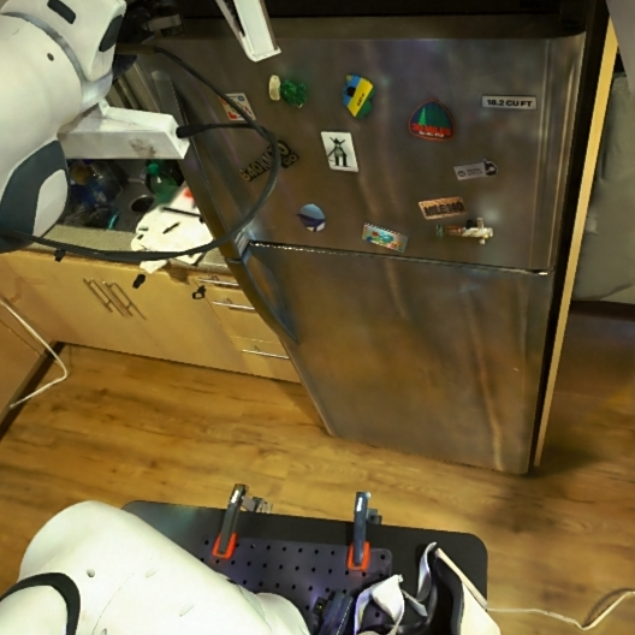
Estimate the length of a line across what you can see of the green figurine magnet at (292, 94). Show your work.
Real size ≈ 6.0 cm
Edge pixels: (269, 88), (306, 98)
Size in pixels = sqrt((306 - 269)^2 + (98 - 88)^2) = 38 px
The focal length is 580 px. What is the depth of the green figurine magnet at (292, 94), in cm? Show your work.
Depth = focal length * real size / size in pixels = 580 * 6.0 / 38 = 91.6 cm
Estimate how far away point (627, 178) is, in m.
1.507
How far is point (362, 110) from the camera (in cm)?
94.4
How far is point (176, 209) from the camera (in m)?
1.934
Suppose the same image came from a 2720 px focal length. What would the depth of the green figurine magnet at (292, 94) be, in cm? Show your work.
Depth = focal length * real size / size in pixels = 2720 * 6.0 / 38 = 429.5 cm
